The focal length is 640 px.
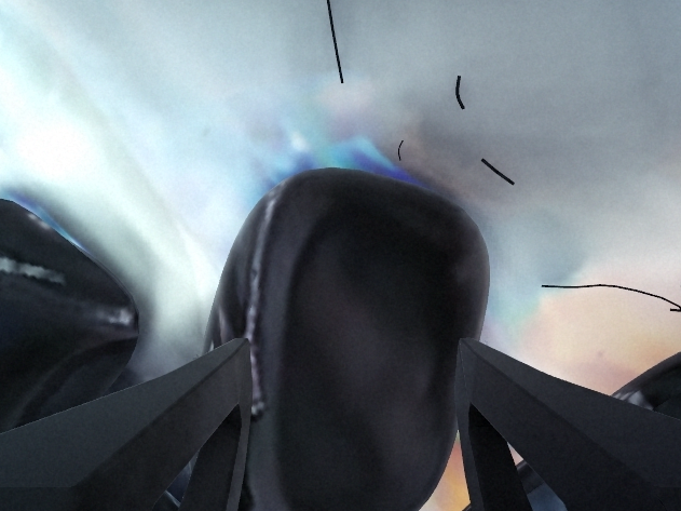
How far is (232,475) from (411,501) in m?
0.11

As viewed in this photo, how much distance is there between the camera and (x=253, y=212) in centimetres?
19.5

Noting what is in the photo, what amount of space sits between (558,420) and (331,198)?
11.0cm

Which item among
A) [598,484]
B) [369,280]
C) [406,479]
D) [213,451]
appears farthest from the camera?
[406,479]

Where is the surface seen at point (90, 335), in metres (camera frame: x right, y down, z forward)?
(-0.075, 0.024, 0.194)

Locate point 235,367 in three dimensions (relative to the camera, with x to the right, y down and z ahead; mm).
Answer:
(-18, 20, 112)

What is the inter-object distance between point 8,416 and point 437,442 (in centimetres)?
13.3

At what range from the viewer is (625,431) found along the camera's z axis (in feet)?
0.22

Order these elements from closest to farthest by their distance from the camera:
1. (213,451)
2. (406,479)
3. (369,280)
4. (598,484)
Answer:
(598,484)
(213,451)
(369,280)
(406,479)

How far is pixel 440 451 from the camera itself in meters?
0.21

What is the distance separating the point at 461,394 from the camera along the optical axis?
124mm

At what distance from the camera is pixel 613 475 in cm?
6.0

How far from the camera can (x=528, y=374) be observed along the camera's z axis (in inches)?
3.73

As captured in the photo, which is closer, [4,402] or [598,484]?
[598,484]

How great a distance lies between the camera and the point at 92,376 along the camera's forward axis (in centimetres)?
20.4

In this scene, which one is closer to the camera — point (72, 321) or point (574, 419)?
point (574, 419)

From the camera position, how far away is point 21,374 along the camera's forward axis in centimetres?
19.0

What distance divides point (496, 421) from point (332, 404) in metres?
0.09

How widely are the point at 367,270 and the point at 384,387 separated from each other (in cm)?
3.6

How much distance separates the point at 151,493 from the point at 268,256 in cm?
11.0

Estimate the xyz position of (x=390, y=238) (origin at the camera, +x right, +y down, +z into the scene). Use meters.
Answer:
(0.013, -0.005, 0.173)

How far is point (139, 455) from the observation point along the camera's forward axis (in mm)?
68

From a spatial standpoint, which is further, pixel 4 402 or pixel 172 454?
pixel 4 402
